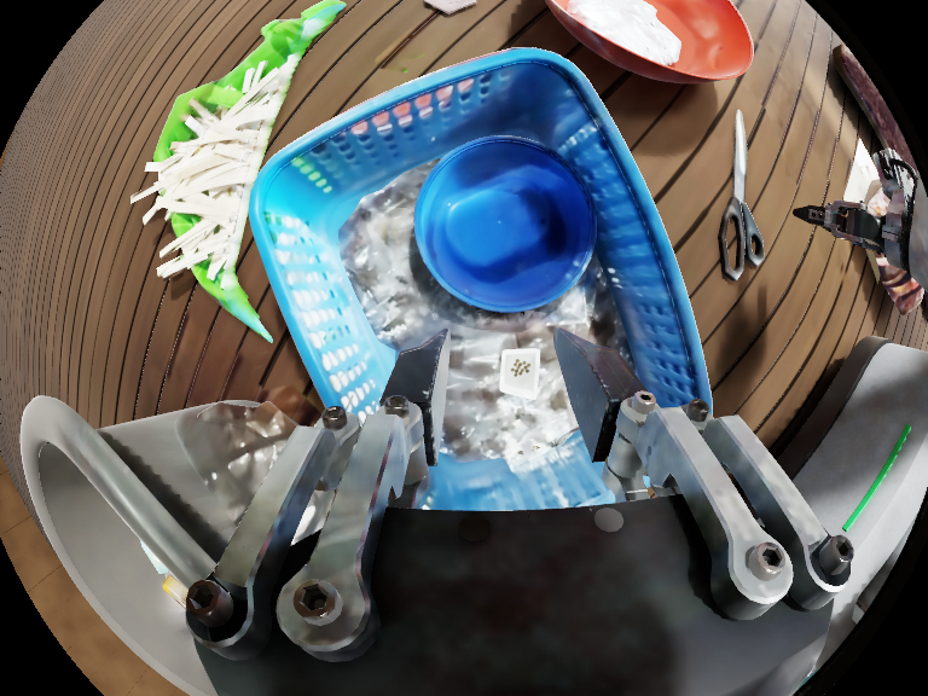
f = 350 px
How far does the blue bowl near (511, 199) sit to either side of the jaws (cm)? Count left as positive.
-2.8
what is distance of the point at (400, 185) to the camera
Measure in cm.
33.1
In the end effector frame, what up/down move lines me up with the blue bowl near (511, 199) (cm)? Positive means up.
4.5
Give me the in-plane correction for aiming the gripper at the point at (337, 179). Measure in cm. Use signs: + is left and up.
(14.6, 7.3)
if the hand moves 50 cm straight ahead, does it still fall short of the blue bowl near (511, 199)
No.
Left or right: which way must the jaws travel to line up with the point at (400, 185)?
left
